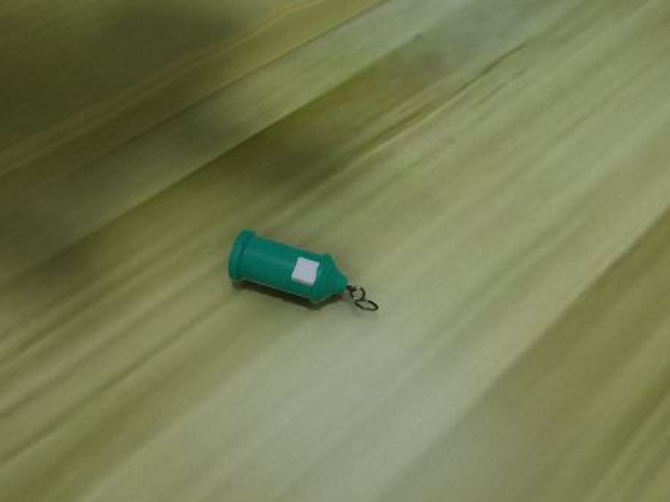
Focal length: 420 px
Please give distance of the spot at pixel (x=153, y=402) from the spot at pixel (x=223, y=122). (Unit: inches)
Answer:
Around 4.7 inches.
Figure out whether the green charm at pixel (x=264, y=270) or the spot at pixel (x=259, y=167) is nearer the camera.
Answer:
The green charm at pixel (x=264, y=270).
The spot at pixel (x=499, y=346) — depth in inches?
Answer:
Around 5.8 inches.
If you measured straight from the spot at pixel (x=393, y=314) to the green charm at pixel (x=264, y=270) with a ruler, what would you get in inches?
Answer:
Around 1.9 inches.
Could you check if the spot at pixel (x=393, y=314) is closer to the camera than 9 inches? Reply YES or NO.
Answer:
YES.
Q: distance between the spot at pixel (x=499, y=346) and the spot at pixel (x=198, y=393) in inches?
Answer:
Around 4.1 inches.
